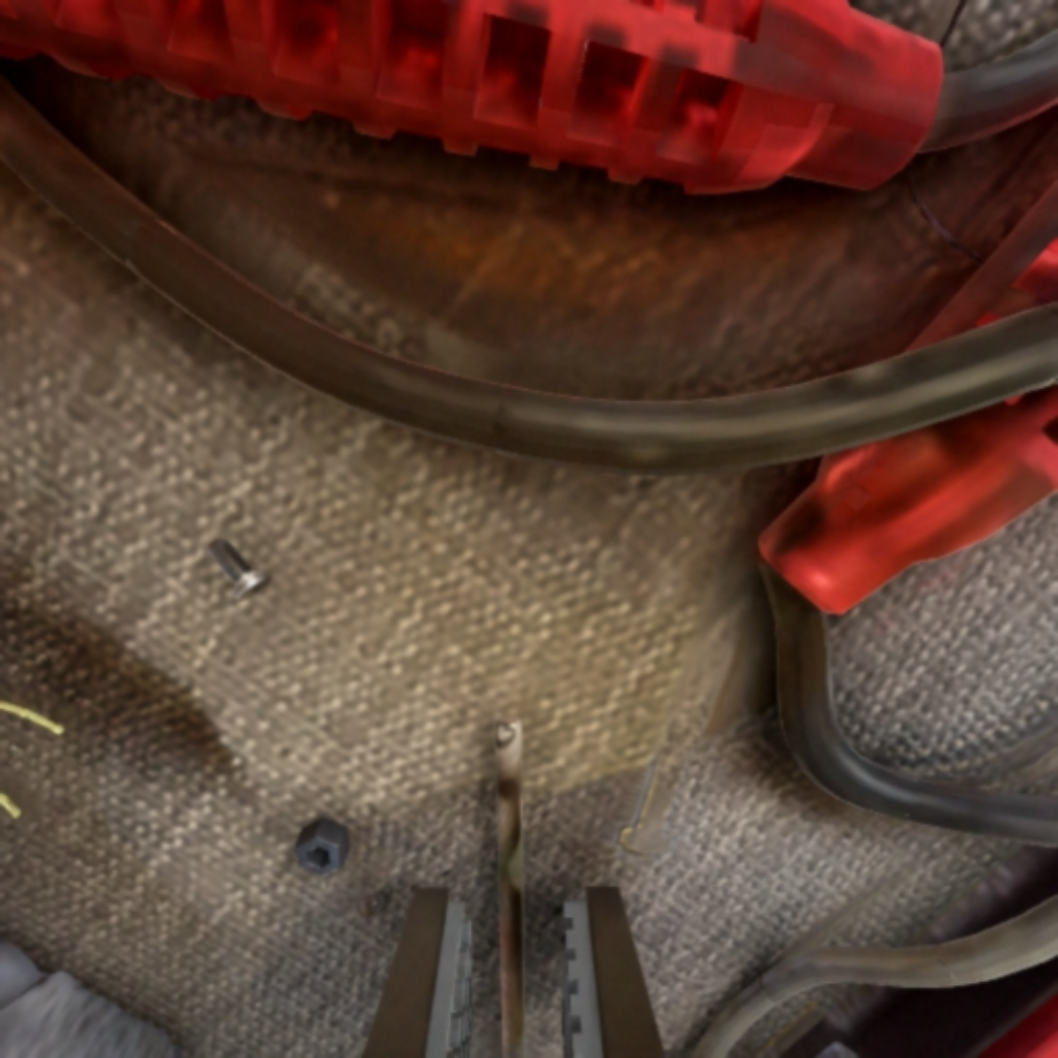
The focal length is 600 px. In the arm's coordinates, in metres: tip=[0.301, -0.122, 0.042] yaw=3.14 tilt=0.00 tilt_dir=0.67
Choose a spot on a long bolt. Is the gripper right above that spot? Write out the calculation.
Long bolt: pixel (507, 722)
Going straight down, the gripper lands at: (518, 939)
Error right in the picture: about -0.001 m
Error up in the picture: about 0.036 m
Picture right, in the arm's axes = (cos(yaw), sin(yaw)) = (cos(3.14), sin(3.14)) = (-1.000, 0.002)
Picture up, in the arm's axes = (-sin(yaw), cos(yaw)) = (-0.002, -1.000)
Move = error right * picture right + error up * picture up = -0.001 * (-1.000, 0.002) + 0.036 * (-0.002, -1.000) = (0.001, -0.036) m
Target = tip + move = (0.301, -0.122) + (0.001, -0.036) = (0.302, -0.158) m
Distance to move = sqrt(0.001^2 + (-0.036)^2) = 0.036 m
Lined up (within 0.02 m)? 0.036 >= 0.02, so no
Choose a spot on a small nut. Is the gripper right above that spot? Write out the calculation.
Small nut: pixel (329, 844)
Going straight down, the gripper lands at: (518, 939)
Error right in the picture: about -0.026 m
Error up in the picture: about 0.017 m
Picture right, in the arm's axes = (cos(yaw), sin(yaw)) = (cos(3.14), sin(3.14)) = (-1.000, 0.002)
Picture up, in the arm's axes = (-sin(yaw), cos(yaw)) = (-0.002, -1.000)
Move = error right * picture right + error up * picture up = -0.026 * (-1.000, 0.002) + 0.017 * (-0.002, -1.000) = (0.026, -0.017) m
Target = tip + move = (0.301, -0.122) + (0.026, -0.017) = (0.327, -0.139) m
Distance to move = sqrt(0.026^2 + (-0.017)^2) = 0.031 m
Lined up (within 0.02 m)? 0.031 >= 0.02, so no
